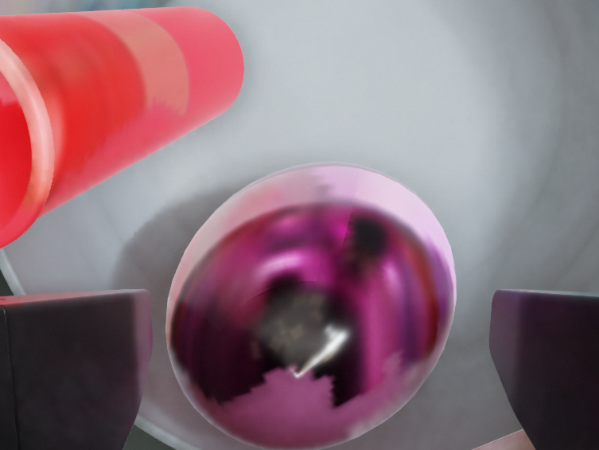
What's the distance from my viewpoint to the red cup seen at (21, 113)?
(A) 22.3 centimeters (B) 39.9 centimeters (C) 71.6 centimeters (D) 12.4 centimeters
D
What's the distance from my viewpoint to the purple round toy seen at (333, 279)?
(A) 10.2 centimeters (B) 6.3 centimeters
A
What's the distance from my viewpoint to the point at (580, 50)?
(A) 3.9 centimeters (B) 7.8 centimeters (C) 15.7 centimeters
C
